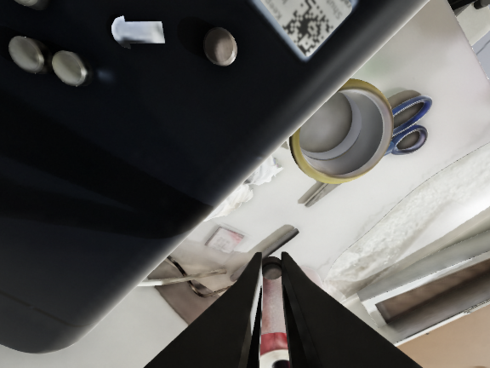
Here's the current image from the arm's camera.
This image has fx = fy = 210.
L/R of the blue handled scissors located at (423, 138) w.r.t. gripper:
right
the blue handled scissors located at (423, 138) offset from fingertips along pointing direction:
0.16 metres
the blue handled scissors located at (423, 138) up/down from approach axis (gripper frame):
up: 0.04 metres
